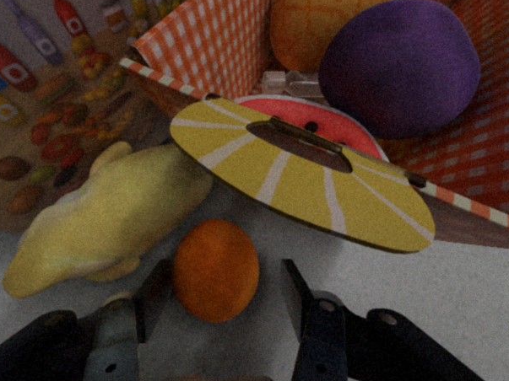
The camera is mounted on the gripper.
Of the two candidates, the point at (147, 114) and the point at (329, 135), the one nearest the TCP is the point at (329, 135).
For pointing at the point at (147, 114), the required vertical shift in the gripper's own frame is up.
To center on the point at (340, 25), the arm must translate right.
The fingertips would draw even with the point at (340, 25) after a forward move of 1.6 inches.
